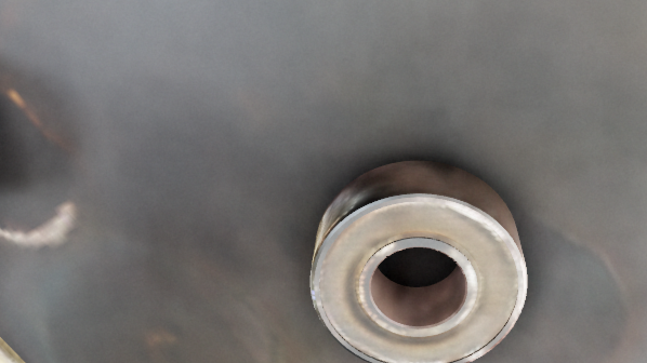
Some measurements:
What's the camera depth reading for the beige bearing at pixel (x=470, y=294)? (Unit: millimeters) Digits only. 140
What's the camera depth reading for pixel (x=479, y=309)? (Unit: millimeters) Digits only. 141
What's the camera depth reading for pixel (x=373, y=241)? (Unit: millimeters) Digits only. 137
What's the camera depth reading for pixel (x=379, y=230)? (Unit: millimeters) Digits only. 136
